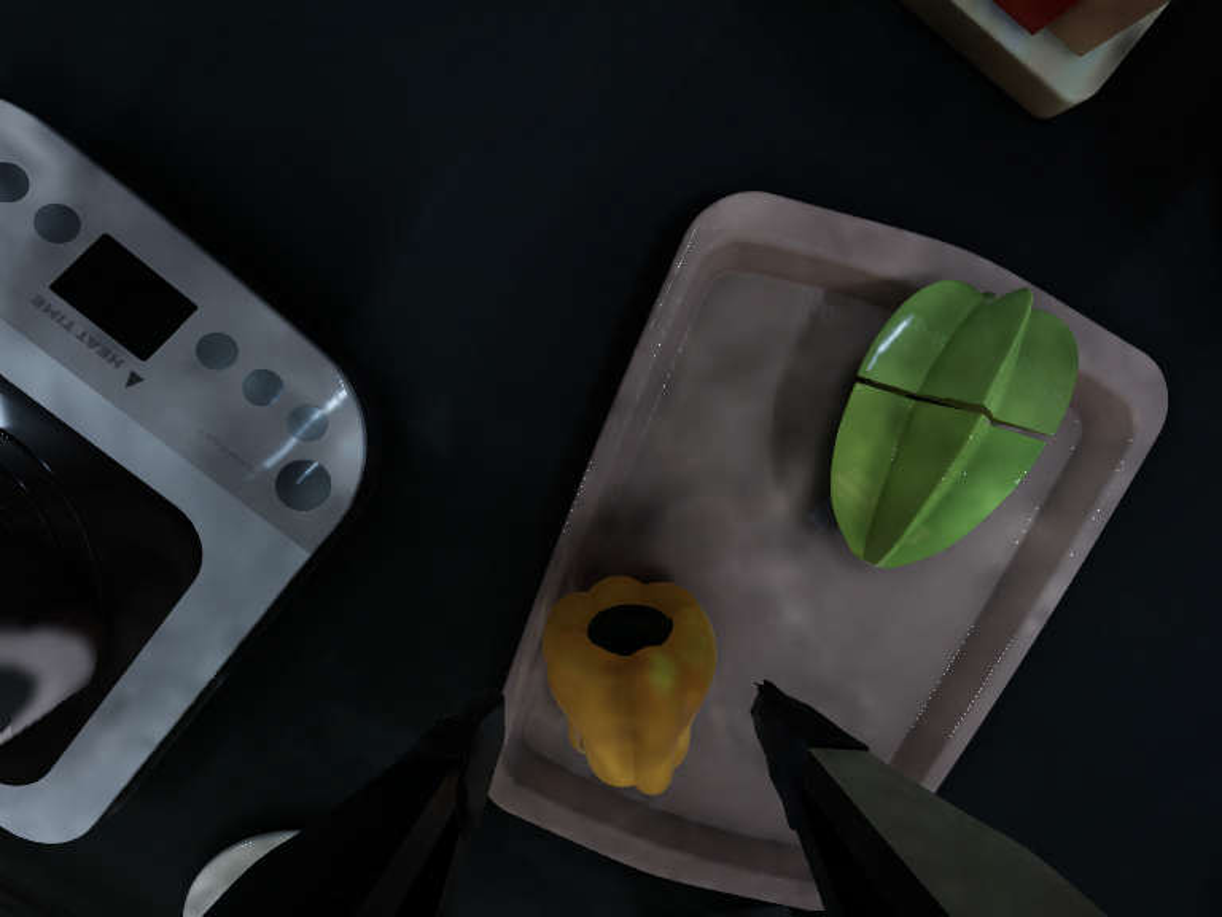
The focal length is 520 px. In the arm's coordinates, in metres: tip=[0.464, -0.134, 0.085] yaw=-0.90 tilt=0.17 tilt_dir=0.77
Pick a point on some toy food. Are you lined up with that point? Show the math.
Toy food: pixel (618, 647)
Spot straight below the gripper: (627, 655)
Error right in the image ≈ -0.004 m
Error up in the image ≈ 0.007 m
Image right, in the arm's axes = (cos(yaw), sin(yaw)) = (cos(-0.90), sin(-0.90)) = (0.622, -0.783)
Image up, in the arm's axes = (-sin(yaw), cos(yaw)) = (0.783, 0.622)
Move = error right × image right + error up × image up = -0.004 × (0.622, -0.783) + 0.007 × (0.783, 0.622) = (0.003, 0.007) m
Target = tip + move = (0.464, -0.134) + (0.003, 0.007) = (0.467, -0.127) m
Length of the move = √(0.003² + 0.007²) = 0.008 m
Lined up (within 0.02 m)? 0.008 < 0.02, so yes
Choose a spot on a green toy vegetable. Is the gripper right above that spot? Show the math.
Green toy vegetable: pixel (902, 438)
Spot straight below the gripper: (627, 655)
Error right in the image ≈ 0.070 m
Error up in the image ≈ 0.064 m
Image right, in the arm's axes = (cos(yaw), sin(yaw)) = (cos(-0.90), sin(-0.90)) = (0.622, -0.783)
Image up, in the arm's axes = (-sin(yaw), cos(yaw)) = (0.783, 0.622)
Move = error right × image right + error up × image up = 0.070 × (0.622, -0.783) + 0.064 × (0.783, 0.622) = (0.094, -0.015) m
Target = tip + move = (0.464, -0.134) + (0.094, -0.015) = (0.558, -0.149) m
Length of the move = √(0.094² + (-0.015)²) = 0.095 m
Lined up (within 0.02 m)? 0.095 ≥ 0.02, so no
